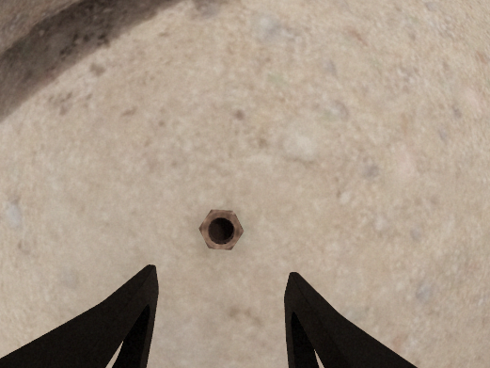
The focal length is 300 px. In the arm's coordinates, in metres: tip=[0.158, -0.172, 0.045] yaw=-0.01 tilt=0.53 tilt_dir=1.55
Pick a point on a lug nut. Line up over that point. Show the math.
Lug nut: at (219, 231)
Where the gripper would land: (222, 259)
Error right in the picture ≈ -0.002 m
Error up in the picture ≈ 0.015 m
Picture right, in the arm's axes = (cos(yaw), sin(yaw)) = (cos(-0.01), sin(-0.01)) = (1.000, -0.010)
Picture up, in the arm's axes = (-sin(yaw), cos(yaw)) = (0.010, 1.000)
Move = error right · picture right + error up · picture up = -0.002 · (1.000, -0.010) + 0.015 · (0.010, 1.000) = (-0.002, 0.015) m
Goal = tip + move = (0.158, -0.172) + (-0.002, 0.015) = (0.156, -0.157) m
Length of the move = √((-0.002)² + 0.015²) = 0.015 m
Already lined up (within 0.02 m)? 0.015 < 0.02, so yes
